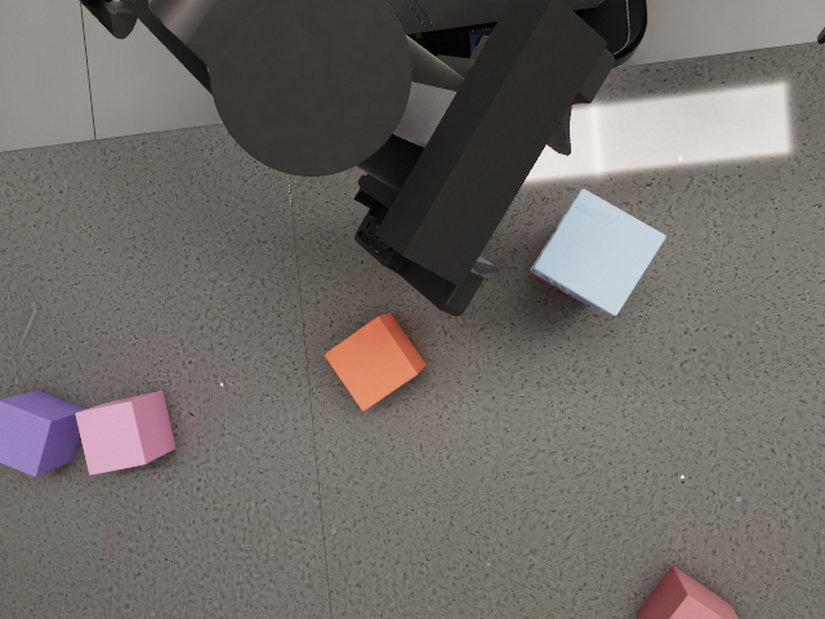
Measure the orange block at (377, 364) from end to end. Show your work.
Actual span ~ 5.5 cm
Endpoints: (355, 332), (395, 389)
Apparent span = sqrt((395 - 355)**2 + (389 - 332)**2) = 70 px
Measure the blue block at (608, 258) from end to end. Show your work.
Actual span ~ 5.7 cm
Endpoints: (556, 226), (640, 277)
Apparent span = sqrt((640 - 556)**2 + (277 - 226)**2) = 98 px
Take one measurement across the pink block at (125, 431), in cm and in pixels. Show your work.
Actual span ~ 5.8 cm
Endpoints: (118, 399), (133, 466)
Apparent span = sqrt((133 - 118)**2 + (466 - 399)**2) = 69 px
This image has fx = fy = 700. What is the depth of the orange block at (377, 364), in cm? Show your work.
Distance = focal length * actual span / apparent span = 700 * 5.5 / 70 = 55.0 cm
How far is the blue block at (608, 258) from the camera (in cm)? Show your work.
Distance = focal length * actual span / apparent span = 700 * 5.7 / 98 = 40.7 cm
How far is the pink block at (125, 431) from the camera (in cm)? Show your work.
Distance = focal length * actual span / apparent span = 700 * 5.8 / 69 = 58.8 cm
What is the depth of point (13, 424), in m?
0.608
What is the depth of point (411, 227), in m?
0.222
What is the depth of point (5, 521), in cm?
67.4
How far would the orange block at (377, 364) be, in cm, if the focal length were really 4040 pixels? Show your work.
Distance = focal length * actual span / apparent span = 4040 * 5.5 / 70 = 317.4 cm
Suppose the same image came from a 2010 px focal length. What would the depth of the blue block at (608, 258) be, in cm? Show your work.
Distance = focal length * actual span / apparent span = 2010 * 5.7 / 98 = 116.9 cm
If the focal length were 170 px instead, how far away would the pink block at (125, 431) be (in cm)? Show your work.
Distance = focal length * actual span / apparent span = 170 * 5.8 / 69 = 14.3 cm
